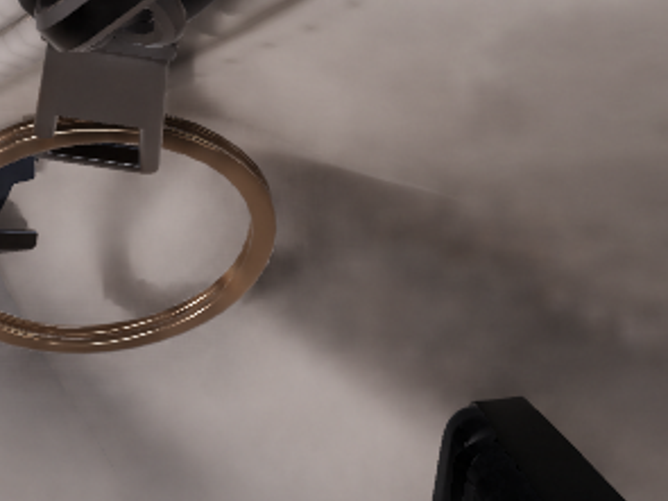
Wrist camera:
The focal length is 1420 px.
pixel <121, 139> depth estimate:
10.0 cm
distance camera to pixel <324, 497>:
12.6 cm
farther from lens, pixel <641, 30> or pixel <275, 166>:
Pixel <275, 166>
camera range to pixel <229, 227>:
12.4 cm
